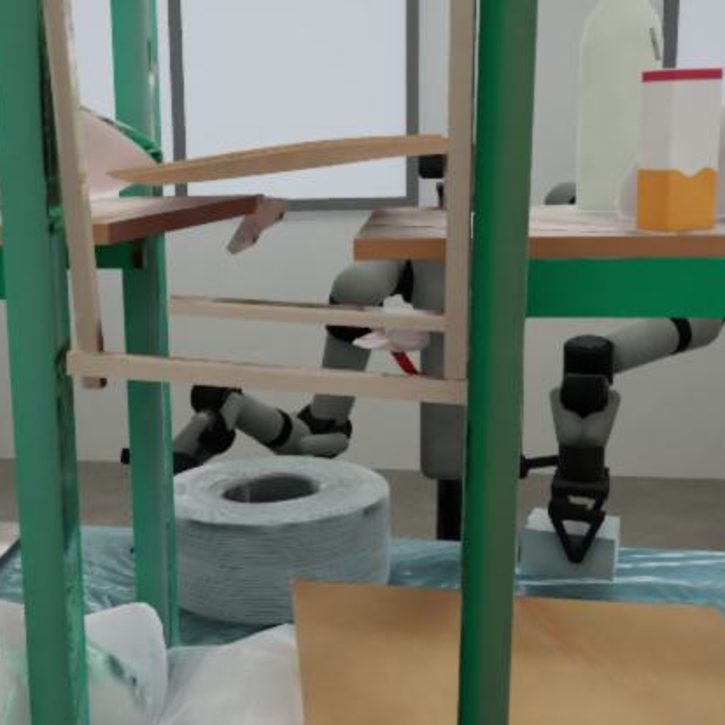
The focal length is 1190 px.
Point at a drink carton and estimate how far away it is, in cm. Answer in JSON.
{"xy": [669, 168], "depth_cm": 89.2}
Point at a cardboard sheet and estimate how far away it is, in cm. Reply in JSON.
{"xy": [265, 156], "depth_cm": 92.9}
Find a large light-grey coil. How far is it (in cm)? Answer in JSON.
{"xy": [274, 540], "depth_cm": 144.6}
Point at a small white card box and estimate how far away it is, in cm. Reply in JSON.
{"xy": [606, 541], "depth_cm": 148.9}
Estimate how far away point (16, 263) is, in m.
0.93
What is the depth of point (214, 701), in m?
1.13
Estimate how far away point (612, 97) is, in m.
1.06
